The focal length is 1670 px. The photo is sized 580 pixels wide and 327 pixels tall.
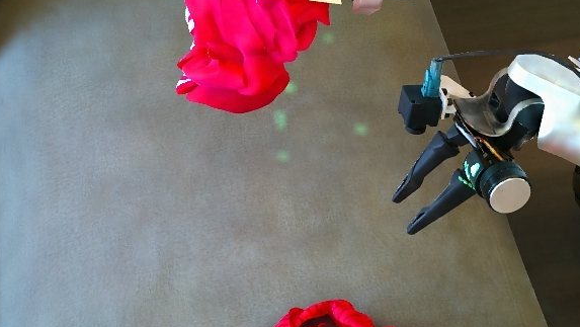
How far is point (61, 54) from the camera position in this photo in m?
2.099

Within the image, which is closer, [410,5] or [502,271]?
[502,271]

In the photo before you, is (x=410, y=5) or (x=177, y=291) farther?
(x=410, y=5)

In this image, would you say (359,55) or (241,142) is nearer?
(241,142)

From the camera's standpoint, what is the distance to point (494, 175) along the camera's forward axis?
1.450 meters

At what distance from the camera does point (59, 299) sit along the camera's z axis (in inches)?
69.33

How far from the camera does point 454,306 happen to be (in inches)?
66.11

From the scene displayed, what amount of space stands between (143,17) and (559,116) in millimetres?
795

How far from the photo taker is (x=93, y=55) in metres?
2.074

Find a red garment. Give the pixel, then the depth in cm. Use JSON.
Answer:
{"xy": [247, 29], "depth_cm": 167.6}

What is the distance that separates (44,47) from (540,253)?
71.1 cm

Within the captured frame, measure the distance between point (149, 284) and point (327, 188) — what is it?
225 millimetres

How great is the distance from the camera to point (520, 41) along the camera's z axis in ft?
8.557

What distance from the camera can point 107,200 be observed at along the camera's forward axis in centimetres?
185.1

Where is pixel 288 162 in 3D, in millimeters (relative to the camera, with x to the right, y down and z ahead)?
(-1, -1, 1852)

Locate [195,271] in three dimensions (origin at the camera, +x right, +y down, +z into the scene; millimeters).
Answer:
(-98, 112, 1737)

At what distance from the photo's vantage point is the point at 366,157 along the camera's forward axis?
6.085 feet

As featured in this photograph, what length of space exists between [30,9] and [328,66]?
456 mm
